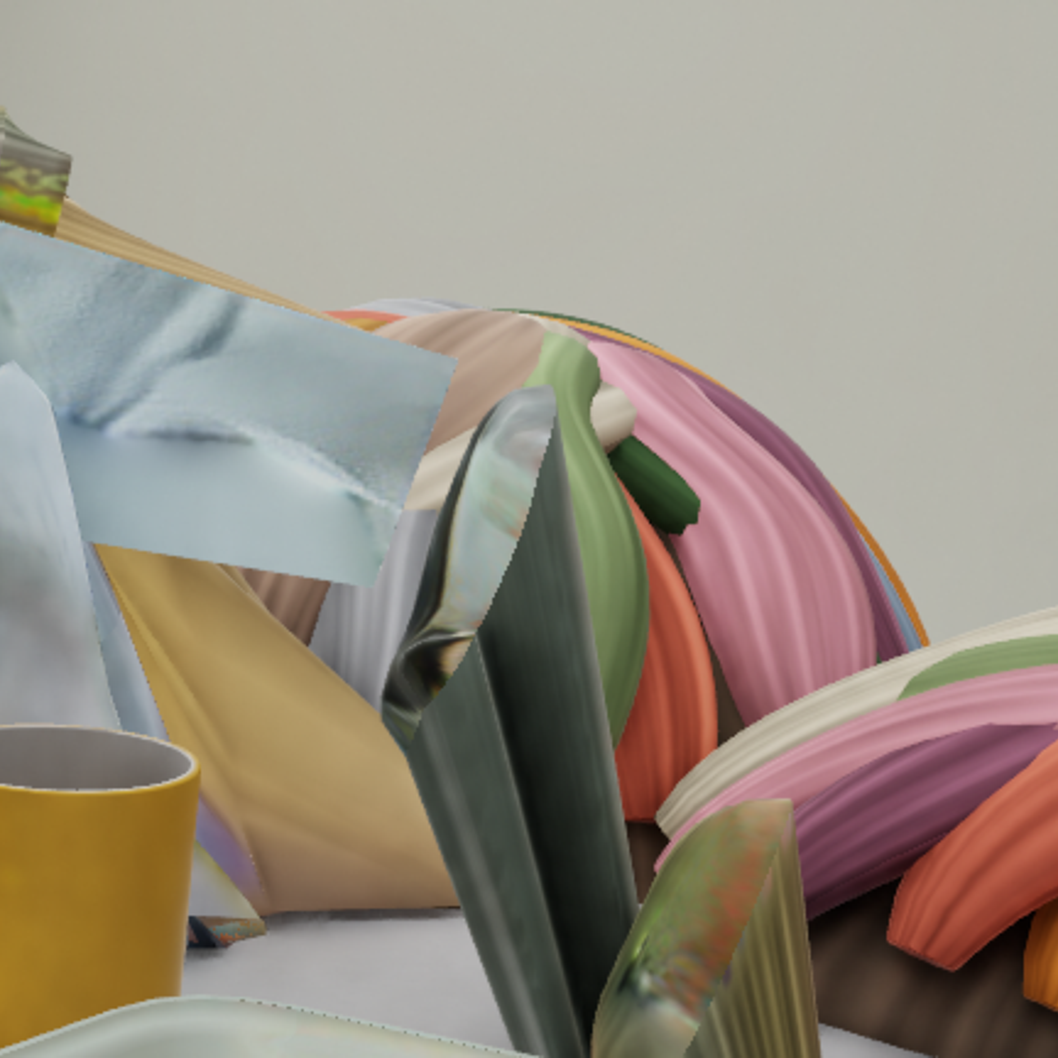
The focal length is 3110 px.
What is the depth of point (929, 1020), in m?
1.064
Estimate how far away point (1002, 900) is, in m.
1.044
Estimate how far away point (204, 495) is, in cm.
101.8
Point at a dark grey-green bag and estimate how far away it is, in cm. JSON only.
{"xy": [517, 704], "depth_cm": 96.7}
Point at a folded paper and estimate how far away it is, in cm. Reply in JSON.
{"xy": [317, 456], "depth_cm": 100.9}
